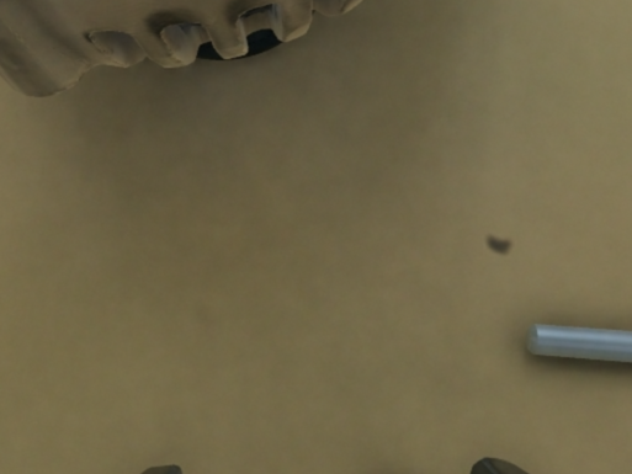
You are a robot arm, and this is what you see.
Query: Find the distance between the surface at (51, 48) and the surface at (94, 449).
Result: 3.4 inches
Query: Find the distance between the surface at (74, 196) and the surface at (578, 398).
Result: 5.1 inches
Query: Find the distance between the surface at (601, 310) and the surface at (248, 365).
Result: 3.1 inches
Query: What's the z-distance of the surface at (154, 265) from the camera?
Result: 5.4 inches
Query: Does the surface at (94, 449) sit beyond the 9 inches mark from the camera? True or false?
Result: false
